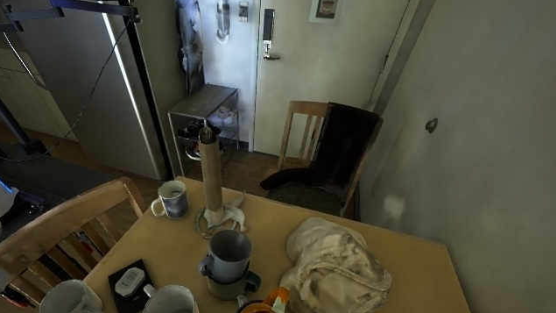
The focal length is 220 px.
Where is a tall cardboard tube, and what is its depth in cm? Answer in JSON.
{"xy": [212, 160], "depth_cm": 49.2}
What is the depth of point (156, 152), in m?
1.629
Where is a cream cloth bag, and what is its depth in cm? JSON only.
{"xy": [333, 288], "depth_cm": 45.0}
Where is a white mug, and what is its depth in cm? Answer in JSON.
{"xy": [78, 299], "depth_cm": 48.9}
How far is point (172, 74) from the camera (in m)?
1.567
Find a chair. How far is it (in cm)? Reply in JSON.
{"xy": [21, 251], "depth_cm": 49.0}
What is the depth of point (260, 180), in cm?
200.2
